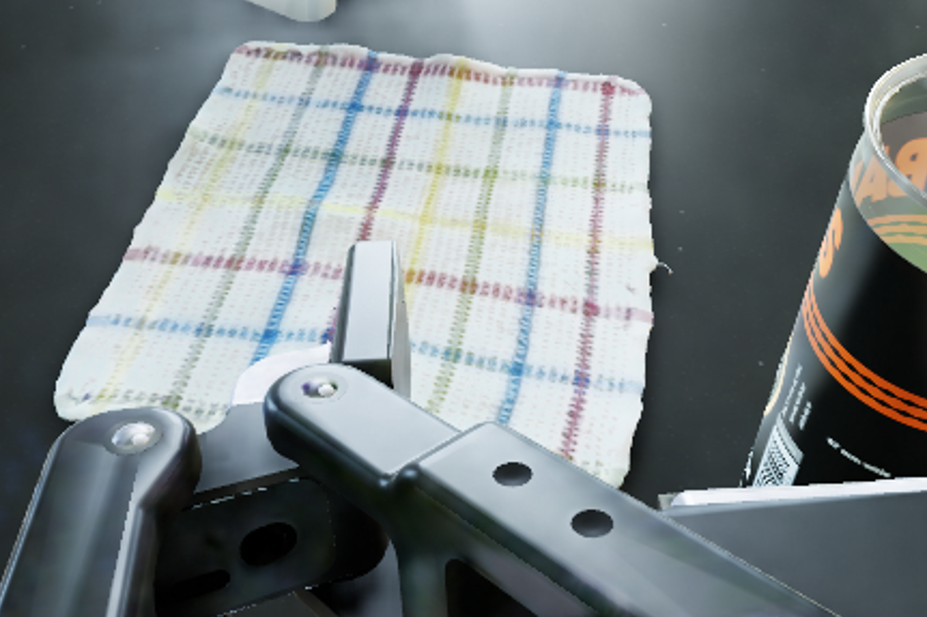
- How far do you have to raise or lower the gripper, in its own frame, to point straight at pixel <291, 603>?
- 0.215m down.
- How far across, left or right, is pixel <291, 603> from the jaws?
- 0.097m left.
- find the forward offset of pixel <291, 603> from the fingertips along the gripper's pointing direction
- About 0.153m.
